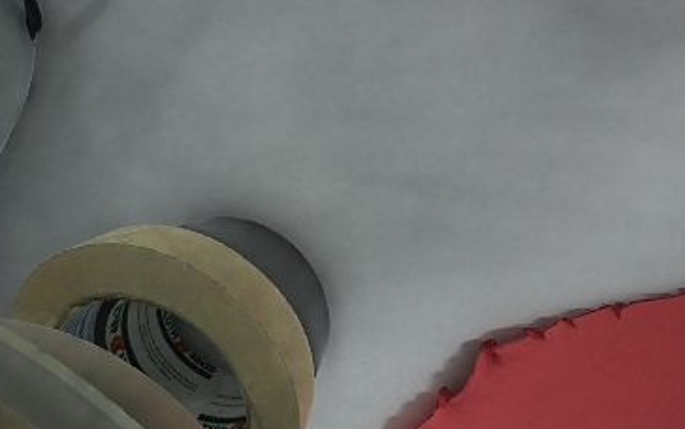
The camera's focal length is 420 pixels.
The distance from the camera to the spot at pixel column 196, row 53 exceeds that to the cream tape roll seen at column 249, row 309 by 59 mm.
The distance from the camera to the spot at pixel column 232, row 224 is 180 mm.
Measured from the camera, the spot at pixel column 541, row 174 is 169 mm away.
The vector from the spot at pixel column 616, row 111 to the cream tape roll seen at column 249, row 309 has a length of 137 mm.
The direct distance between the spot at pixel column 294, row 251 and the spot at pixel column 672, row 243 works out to 139 mm.
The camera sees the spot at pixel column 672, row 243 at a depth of 168 mm.
